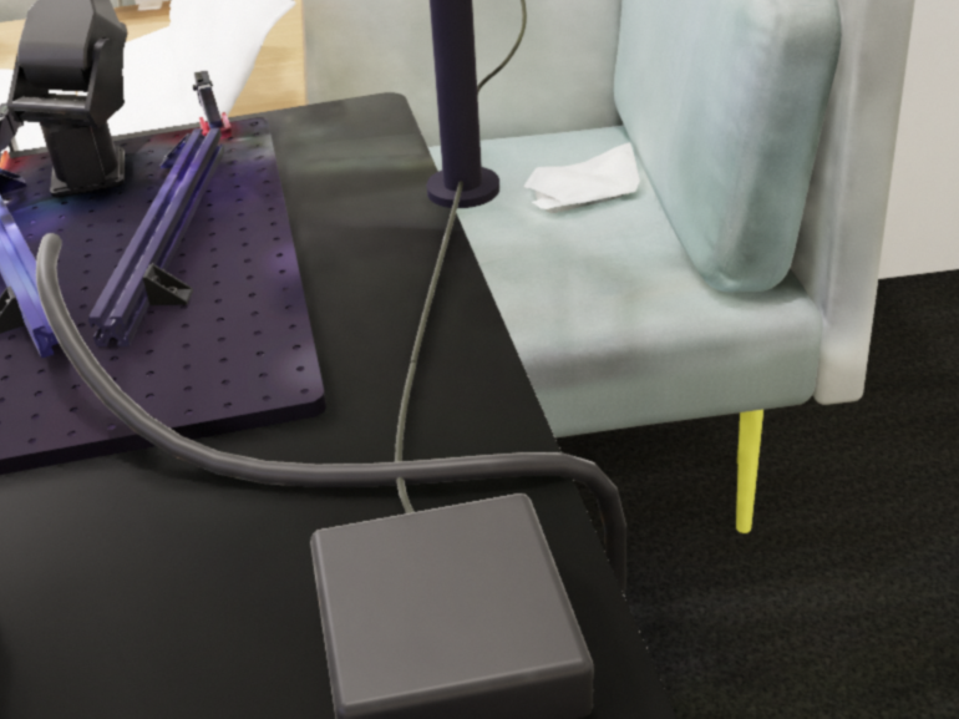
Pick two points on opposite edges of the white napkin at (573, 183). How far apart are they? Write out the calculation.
True size ≈ 15.3 cm
Endpoints: (535, 194), (636, 166)
Size in the image = √((636 - 535)² + (194 - 166)²) = 105 px
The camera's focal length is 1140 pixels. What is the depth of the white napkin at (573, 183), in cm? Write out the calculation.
Distance from the camera = focal length × true size / size in the image = 1140 × 15.3 / 105 = 166.1 cm
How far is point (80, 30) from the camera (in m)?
0.960
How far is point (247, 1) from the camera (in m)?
1.184
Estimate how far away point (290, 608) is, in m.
0.615
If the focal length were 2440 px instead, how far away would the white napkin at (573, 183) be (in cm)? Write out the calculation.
Distance from the camera = focal length × true size / size in the image = 2440 × 15.3 / 105 = 355.5 cm
